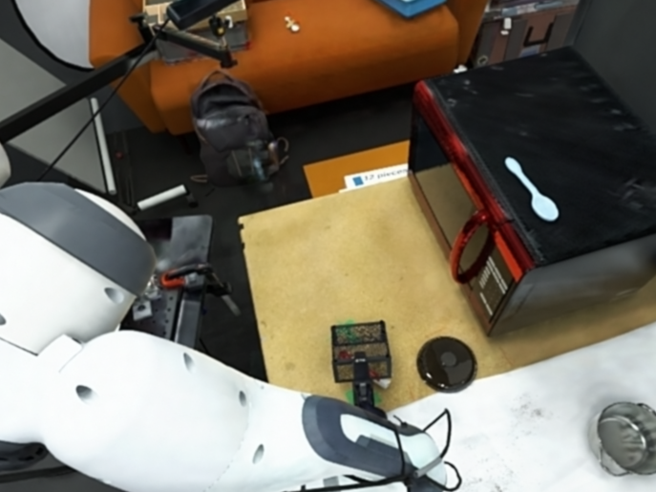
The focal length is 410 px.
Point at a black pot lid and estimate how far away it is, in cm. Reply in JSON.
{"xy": [457, 365], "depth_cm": 83.7}
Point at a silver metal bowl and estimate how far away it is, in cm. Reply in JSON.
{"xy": [637, 450], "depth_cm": 76.3}
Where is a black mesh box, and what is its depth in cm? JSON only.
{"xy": [370, 324], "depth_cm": 83.0}
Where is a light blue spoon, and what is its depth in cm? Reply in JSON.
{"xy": [547, 213], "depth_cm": 66.8}
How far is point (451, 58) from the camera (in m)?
2.058
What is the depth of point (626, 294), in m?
0.886
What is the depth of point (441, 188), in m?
0.860
